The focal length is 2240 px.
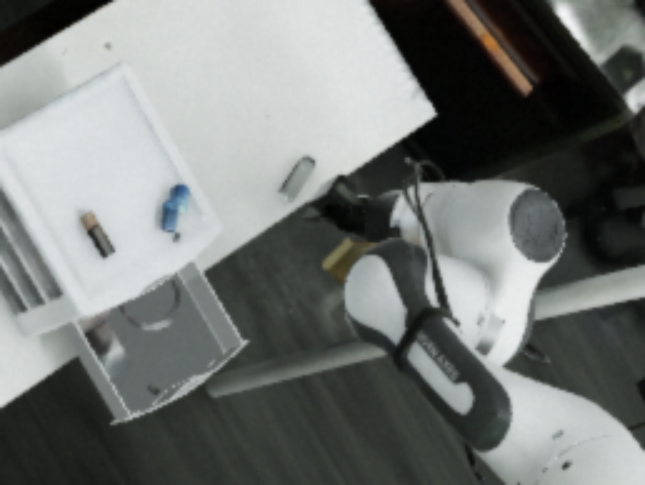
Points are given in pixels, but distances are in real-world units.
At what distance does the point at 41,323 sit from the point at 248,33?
43.5 cm

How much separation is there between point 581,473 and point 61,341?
2.209 ft

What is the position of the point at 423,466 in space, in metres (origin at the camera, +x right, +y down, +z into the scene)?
(0.154, 0.341, 3.425)

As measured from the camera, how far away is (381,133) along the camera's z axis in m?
2.514

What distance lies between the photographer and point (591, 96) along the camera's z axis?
3.097 m

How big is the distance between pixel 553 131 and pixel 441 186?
1.073 meters

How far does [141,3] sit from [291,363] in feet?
2.493

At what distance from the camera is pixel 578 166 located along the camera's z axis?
3.637m

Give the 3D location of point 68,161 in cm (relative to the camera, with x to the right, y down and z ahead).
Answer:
(-24.5, -7.9, 216.3)

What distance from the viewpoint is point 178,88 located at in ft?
7.923

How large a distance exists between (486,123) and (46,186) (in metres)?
1.268

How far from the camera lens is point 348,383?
11.129 ft

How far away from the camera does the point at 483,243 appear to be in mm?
2062

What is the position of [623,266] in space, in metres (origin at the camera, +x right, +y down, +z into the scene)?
(0.487, 0.038, 3.643)

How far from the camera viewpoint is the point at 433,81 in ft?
10.909

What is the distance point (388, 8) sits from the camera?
10.754ft

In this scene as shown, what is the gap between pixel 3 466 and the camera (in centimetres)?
313.6
